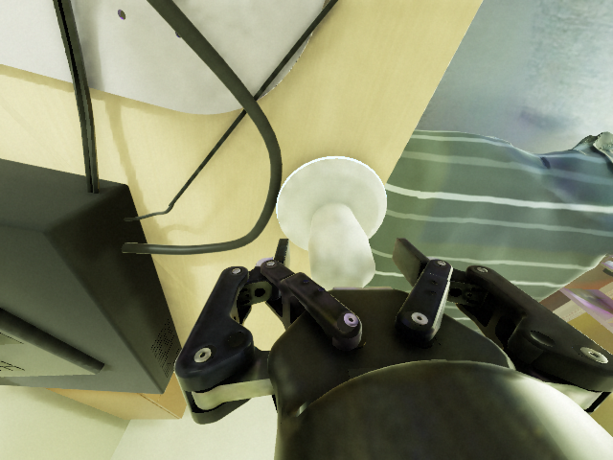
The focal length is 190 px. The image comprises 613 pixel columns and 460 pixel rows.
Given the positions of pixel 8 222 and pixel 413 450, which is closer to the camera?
pixel 413 450

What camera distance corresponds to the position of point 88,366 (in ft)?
0.956

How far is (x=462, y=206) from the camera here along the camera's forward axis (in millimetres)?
901

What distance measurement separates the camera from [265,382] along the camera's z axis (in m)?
0.063

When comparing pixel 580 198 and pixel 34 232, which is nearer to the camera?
pixel 34 232

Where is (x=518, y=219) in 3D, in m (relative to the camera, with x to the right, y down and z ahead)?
(1.047, -0.050, 0.939)

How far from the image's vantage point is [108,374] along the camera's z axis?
1.136ft

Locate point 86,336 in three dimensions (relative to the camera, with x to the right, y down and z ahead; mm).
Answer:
(-299, 145, 258)

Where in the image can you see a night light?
(344, 188)

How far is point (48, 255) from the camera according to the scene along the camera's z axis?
166mm

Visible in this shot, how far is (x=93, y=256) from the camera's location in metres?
0.193

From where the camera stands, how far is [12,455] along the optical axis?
927 mm

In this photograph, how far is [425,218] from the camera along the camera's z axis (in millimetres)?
917

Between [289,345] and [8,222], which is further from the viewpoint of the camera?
[8,222]

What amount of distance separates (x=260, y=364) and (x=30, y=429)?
6.404ft

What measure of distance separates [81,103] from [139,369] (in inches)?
15.88

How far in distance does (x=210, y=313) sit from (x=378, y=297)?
2.90 inches

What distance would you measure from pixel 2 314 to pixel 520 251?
68.35 inches
